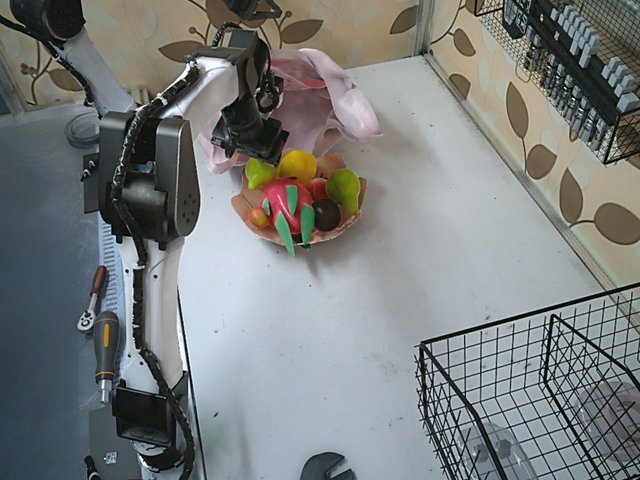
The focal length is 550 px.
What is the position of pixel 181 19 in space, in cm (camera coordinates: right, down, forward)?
(-31.6, -50.2, 125.6)

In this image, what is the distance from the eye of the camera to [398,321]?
2.960ft

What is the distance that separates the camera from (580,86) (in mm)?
701

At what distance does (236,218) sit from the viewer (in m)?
1.062

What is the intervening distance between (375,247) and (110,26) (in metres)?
0.779

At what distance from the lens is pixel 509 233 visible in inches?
40.23

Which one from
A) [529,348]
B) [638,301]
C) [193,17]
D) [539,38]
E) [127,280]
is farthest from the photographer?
[193,17]

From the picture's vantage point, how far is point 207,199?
43.27 inches

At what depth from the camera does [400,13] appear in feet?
4.601

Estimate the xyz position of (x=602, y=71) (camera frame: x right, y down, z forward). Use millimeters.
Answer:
(329, -196, 649)

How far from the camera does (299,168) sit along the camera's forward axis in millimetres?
1031

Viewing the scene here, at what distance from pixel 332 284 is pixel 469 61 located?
667 millimetres

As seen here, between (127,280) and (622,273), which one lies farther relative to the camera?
(622,273)

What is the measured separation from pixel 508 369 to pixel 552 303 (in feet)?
0.516

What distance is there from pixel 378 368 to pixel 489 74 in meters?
0.720

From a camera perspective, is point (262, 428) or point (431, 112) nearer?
point (262, 428)

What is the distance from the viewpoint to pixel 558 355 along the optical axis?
855 millimetres

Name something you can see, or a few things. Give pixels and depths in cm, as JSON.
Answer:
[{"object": "red dragon fruit", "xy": [291, 214], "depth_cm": 95.2}, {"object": "green pear", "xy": [344, 180], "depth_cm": 98.5}]
